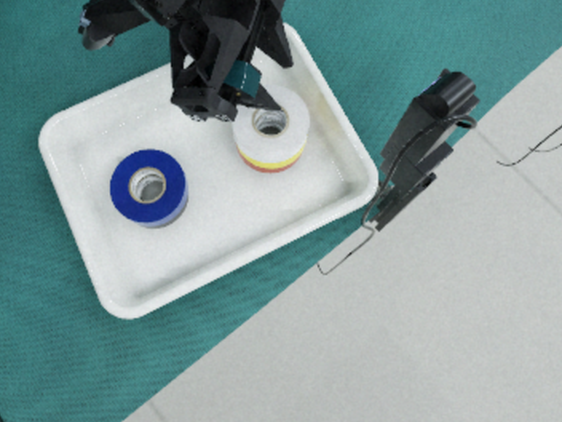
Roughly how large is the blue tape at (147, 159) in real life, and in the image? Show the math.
Actual size ≈ 7.6 cm
Opposite edges: (113, 205), (183, 170)
Size in pixels = √((183 - 113)² + (205 - 170)²) = 78 px
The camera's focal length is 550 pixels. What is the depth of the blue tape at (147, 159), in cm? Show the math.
Distance from the camera = focal length · actual size / size in pixels = 550 · 7.6 / 78 = 53.6 cm
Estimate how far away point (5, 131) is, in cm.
61.1
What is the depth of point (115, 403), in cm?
52.7
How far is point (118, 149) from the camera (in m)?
0.599
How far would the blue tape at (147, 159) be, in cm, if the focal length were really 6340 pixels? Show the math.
Distance from the camera = focal length · actual size / size in pixels = 6340 · 7.6 / 78 = 617.7 cm
